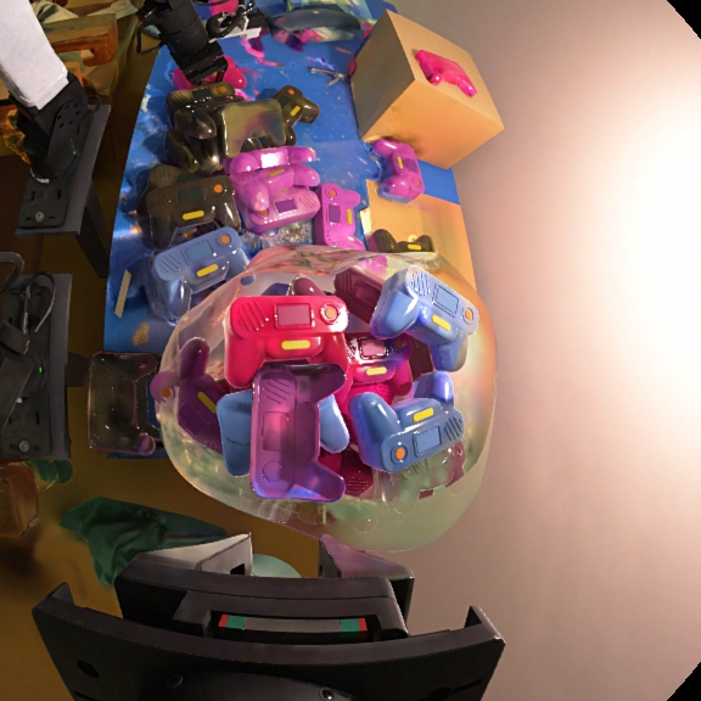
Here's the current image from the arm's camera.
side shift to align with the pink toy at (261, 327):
Left: 3 centimetres.
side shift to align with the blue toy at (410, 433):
Right: 11 centimetres.
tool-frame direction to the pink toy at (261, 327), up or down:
Up.
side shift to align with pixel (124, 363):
Left: 20 centimetres.
